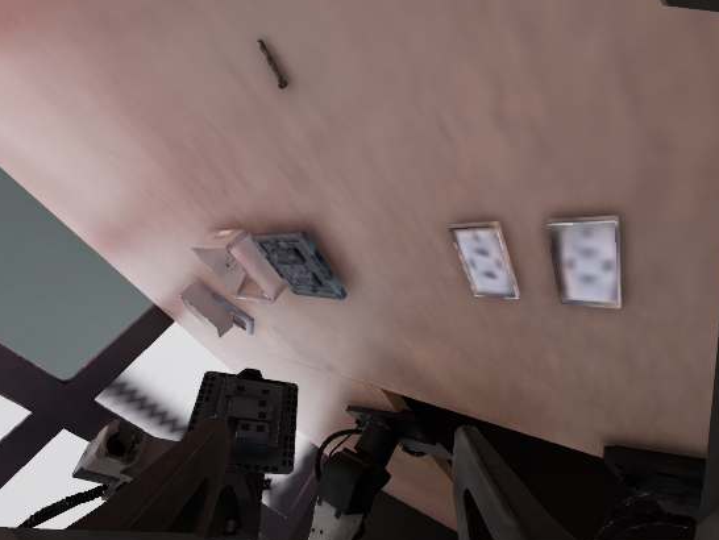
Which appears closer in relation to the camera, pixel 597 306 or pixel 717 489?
pixel 717 489

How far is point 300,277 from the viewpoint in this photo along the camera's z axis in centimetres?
35.8

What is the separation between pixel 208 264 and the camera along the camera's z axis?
0.438 meters

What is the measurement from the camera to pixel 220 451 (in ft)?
0.308

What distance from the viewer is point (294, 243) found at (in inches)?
12.87

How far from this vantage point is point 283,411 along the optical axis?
299mm

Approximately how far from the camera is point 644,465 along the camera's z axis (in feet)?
0.905

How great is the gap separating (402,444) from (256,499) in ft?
1.504

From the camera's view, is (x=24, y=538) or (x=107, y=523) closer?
(x=24, y=538)

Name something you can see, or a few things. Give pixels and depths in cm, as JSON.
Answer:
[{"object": "white switch rocker", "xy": [574, 246], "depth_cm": 18.9}, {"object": "grey switch module", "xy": [275, 248], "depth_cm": 35.2}]

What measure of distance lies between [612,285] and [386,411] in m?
0.455

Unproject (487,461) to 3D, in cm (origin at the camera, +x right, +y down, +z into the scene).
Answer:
(3.1, 4.6, 8.1)

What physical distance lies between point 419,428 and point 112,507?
0.517m

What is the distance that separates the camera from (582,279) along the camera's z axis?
201mm

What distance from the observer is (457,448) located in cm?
9.7

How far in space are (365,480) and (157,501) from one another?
524 mm

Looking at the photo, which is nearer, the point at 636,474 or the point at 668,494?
the point at 668,494

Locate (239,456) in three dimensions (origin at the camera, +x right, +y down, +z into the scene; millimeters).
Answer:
(-89, 138, 257)
